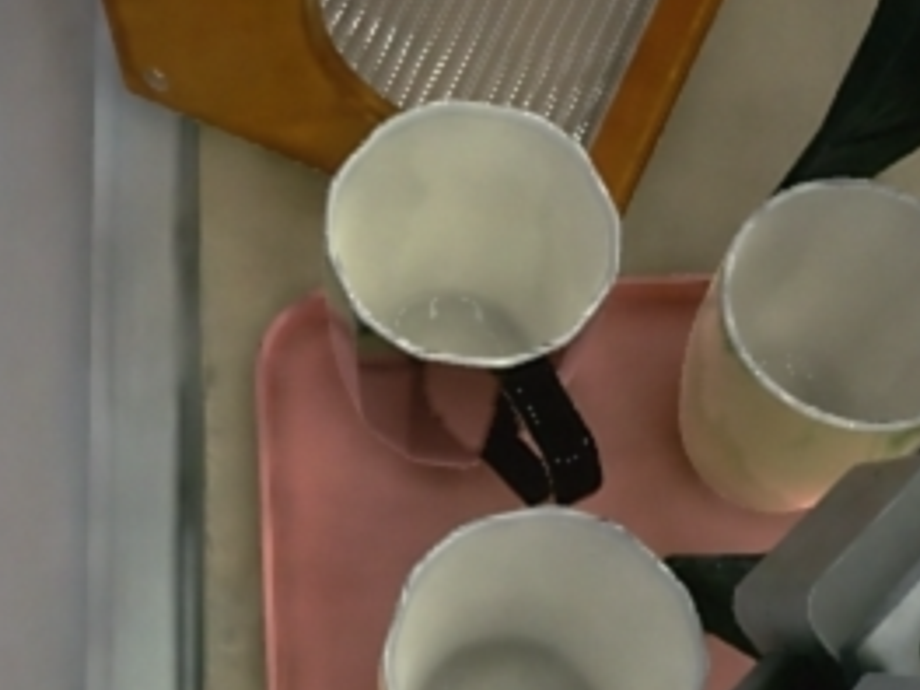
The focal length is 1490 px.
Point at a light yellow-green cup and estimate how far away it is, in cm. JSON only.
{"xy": [529, 688], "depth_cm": 48.3}
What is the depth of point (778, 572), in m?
0.250
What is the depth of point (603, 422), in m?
0.525
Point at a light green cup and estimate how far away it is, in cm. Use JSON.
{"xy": [851, 267], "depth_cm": 48.3}
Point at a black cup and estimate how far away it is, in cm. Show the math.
Location: (453, 264)
Edge pixels: (456, 465), (480, 102)
Span in the image = sqrt((480 - 456)^2 + (465 - 102)^2) = 364 px
True span ≈ 11.4 cm
Depth = focal length * true span / span in the image = 1490 * 11.4 / 364 = 46.7 cm
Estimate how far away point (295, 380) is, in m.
0.520
